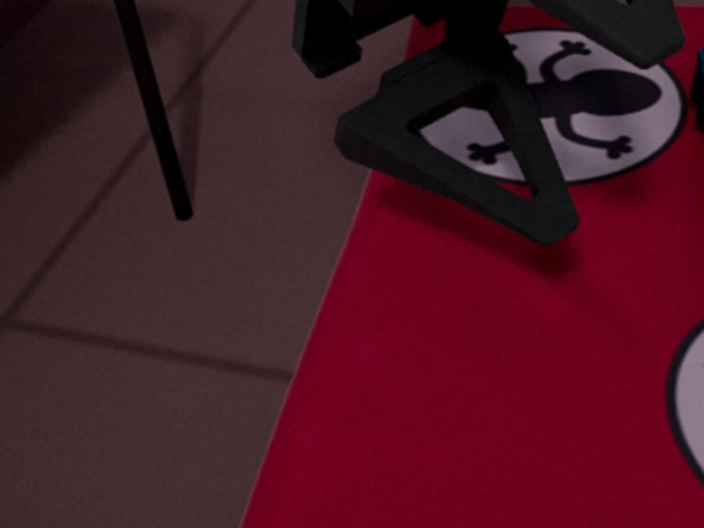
Input: Does pixel 669,496 or pixel 362,284 sit farther from the camera?
Output: Pixel 362,284
Input: How far is pixel 462,94 away from pixel 611,121?
Output: 138 mm
Input: What's the range from the camera to pixel 462,94?
Output: 372 mm
Input: What's the length of the vector from pixel 565,299 to pixel 536,396?
Output: 46 mm
Input: What distance separates pixel 363,111 from the camera?
Output: 364 mm
Input: how far apart pixel 363,111 and pixel 362,284
Output: 86 mm
Input: How far away does pixel 536,396 sit from the point where this was shot?
Output: 384 mm
